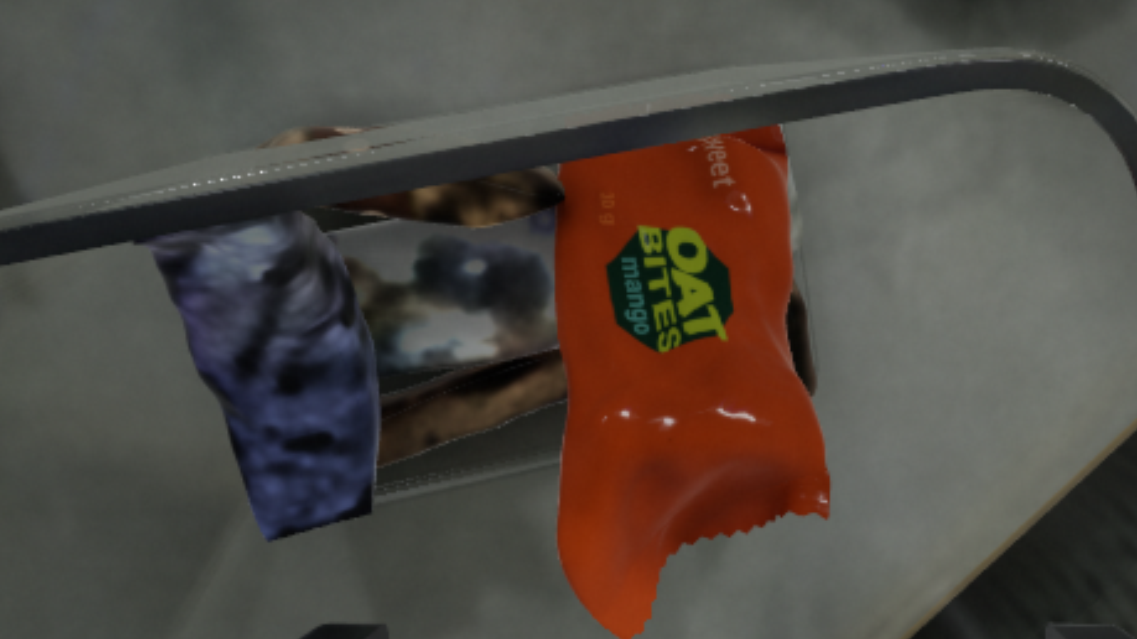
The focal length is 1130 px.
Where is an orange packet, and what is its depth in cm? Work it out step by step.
Pixel: (682, 347)
Opposite edges: (567, 401), (794, 371)
Span in the image = √((794 - 567)² + (401 - 371)²) = 229 px
True span ≈ 4.2 cm
Distance from the camera = focal length · true span / span in the image = 1130 · 4.2 / 229 = 20.7 cm
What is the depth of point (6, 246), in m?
0.11
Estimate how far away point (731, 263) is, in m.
0.22
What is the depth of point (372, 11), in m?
0.25
